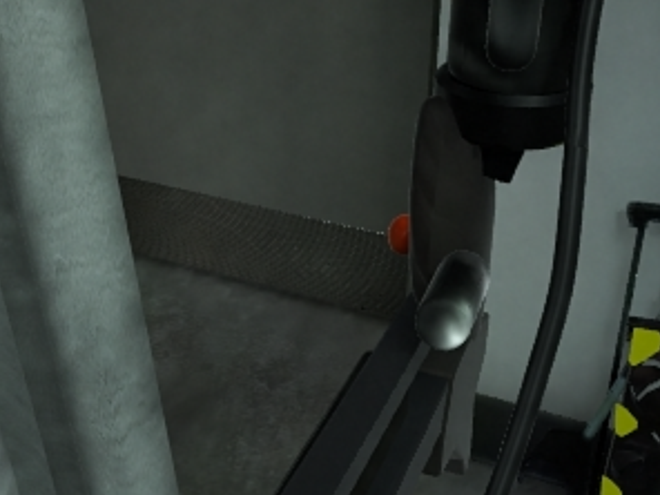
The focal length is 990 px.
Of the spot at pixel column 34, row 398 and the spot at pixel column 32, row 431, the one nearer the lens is the spot at pixel column 32, row 431.
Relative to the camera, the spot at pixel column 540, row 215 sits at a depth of 1.6 meters.
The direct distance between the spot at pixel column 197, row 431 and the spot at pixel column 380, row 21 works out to 0.9 meters.
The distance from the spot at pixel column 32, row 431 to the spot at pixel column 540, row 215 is 1.2 meters.
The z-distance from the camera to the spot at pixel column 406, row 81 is 2.0 meters.
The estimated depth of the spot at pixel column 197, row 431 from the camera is 2.0 meters.
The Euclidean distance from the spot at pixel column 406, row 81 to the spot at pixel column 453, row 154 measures 1.9 meters.
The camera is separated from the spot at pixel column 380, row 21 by 2.0 meters.
